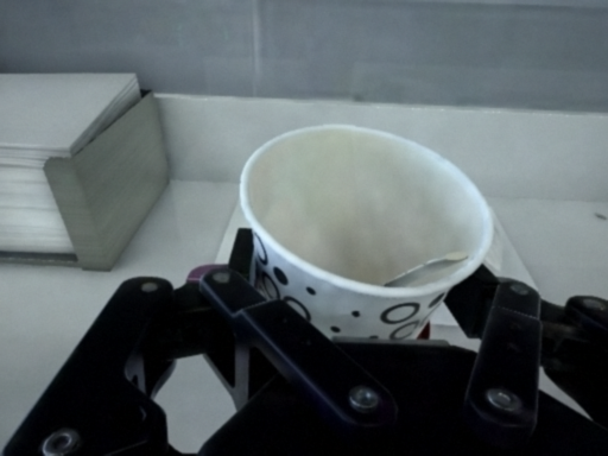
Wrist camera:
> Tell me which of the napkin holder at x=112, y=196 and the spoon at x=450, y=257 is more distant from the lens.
the napkin holder
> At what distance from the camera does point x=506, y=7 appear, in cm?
roughly 38.4 centimeters
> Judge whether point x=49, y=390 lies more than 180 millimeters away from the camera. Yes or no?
no
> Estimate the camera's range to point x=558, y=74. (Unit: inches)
roughly 16.3 inches
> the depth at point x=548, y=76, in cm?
roughly 41.6 centimeters
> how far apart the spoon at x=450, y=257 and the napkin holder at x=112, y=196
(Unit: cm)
roughly 33.5 centimeters
